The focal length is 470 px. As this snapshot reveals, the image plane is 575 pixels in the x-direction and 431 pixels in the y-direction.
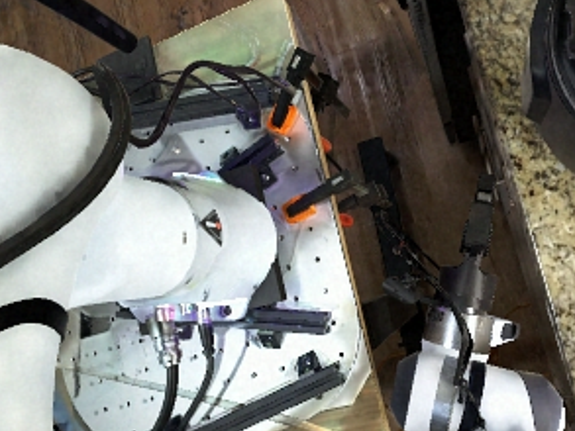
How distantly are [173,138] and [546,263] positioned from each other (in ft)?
1.691

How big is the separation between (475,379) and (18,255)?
424 millimetres

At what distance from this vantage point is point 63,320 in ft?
0.880

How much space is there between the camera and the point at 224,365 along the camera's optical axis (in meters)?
0.627

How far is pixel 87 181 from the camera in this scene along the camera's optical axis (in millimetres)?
234

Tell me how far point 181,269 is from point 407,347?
1.015 metres

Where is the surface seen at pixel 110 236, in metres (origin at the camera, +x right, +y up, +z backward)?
(-0.127, -0.016, -0.376)

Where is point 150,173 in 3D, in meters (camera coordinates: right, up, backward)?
(-0.184, 0.058, -0.703)

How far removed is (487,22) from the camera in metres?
0.575

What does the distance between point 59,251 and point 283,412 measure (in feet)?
1.372

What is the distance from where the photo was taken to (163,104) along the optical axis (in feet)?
2.204

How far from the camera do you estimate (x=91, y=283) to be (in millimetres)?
375

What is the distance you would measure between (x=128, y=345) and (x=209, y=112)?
34.1 cm

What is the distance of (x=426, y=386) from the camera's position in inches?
18.75

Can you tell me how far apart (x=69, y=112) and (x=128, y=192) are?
0.494ft

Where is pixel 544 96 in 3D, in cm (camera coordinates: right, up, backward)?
(23.5, 10.8, -40.6)

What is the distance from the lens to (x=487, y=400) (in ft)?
1.479

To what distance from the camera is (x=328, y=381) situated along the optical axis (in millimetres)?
549
